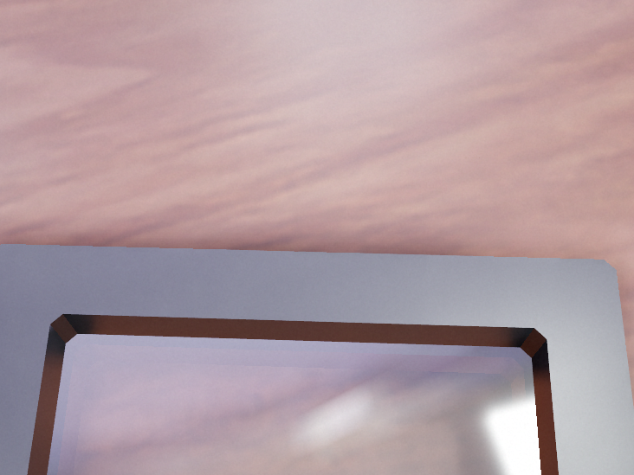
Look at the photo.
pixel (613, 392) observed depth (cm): 9.2
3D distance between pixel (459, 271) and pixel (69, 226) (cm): 5.8
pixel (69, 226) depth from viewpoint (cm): 12.6
